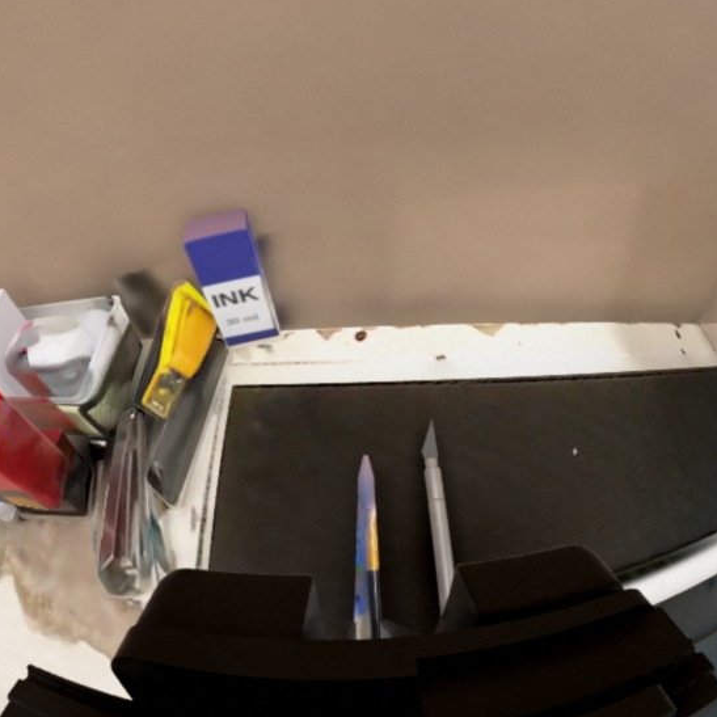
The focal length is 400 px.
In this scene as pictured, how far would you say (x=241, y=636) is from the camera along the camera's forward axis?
3.2 cm

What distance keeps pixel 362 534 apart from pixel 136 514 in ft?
0.454

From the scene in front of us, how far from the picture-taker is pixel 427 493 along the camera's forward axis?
0.190 m

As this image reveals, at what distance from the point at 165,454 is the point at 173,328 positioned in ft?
0.257

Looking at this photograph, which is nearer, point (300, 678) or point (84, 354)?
point (300, 678)

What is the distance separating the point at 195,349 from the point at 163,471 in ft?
0.269

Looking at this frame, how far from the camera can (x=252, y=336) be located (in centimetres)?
27.7

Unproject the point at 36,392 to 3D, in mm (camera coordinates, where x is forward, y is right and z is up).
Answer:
(197, -209, -22)

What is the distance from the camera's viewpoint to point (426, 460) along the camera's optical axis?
0.656 feet

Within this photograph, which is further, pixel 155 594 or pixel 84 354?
pixel 84 354

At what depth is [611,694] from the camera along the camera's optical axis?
0.86 inches

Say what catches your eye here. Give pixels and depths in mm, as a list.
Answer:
- black paintbrush (365, 629): 123 mm
- craft knife (438, 514): 180 mm
- red stamp (29, 476): 145 mm
- ink carton (220, 273): 221 mm

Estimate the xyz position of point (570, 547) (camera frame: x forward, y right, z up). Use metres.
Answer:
(0.043, 0.028, -0.025)

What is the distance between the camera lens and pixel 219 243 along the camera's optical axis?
203 mm

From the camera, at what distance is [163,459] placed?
0.692 ft

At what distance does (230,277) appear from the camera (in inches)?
8.90

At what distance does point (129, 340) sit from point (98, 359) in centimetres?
4.4

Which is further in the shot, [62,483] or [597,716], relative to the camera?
[62,483]
